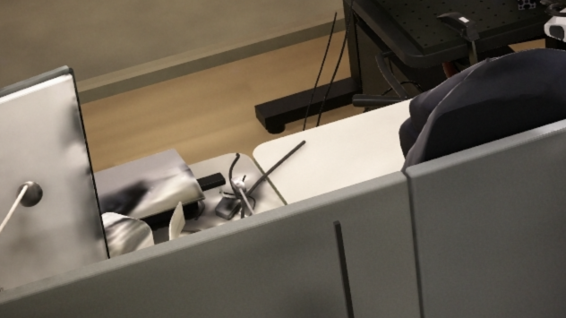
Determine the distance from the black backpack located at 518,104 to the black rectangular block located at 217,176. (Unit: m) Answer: 0.85
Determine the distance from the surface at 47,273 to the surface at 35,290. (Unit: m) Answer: 0.48
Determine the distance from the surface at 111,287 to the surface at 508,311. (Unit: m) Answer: 0.59
